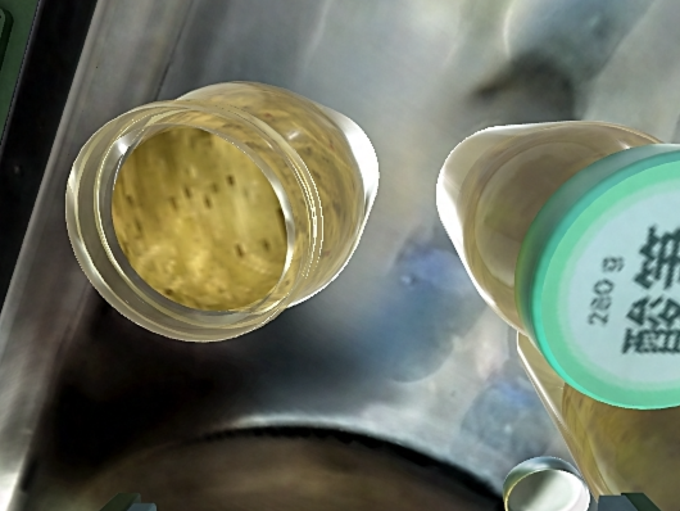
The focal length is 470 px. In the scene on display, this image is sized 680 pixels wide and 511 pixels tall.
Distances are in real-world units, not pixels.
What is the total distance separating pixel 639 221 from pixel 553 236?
1.5cm

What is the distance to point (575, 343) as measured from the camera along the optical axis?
0.08 meters

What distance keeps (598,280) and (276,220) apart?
0.06 meters

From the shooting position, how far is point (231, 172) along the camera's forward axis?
0.10m

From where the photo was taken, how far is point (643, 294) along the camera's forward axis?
0.08 m

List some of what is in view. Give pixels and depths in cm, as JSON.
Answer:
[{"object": "open glass jar", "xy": [171, 220], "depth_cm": 9.9}]

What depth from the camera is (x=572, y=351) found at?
84 millimetres

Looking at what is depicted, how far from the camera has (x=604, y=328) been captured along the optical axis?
0.08 m

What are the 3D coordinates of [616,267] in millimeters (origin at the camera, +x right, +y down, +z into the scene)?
(51, 3, 80)

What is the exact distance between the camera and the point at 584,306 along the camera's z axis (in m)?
0.08

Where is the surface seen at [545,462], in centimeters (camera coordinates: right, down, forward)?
(12.8, 12.9, 26.0)

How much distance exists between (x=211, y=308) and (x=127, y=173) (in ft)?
0.10

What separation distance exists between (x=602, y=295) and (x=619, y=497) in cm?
3.5

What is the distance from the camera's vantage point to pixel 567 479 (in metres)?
0.27

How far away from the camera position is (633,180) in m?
0.07
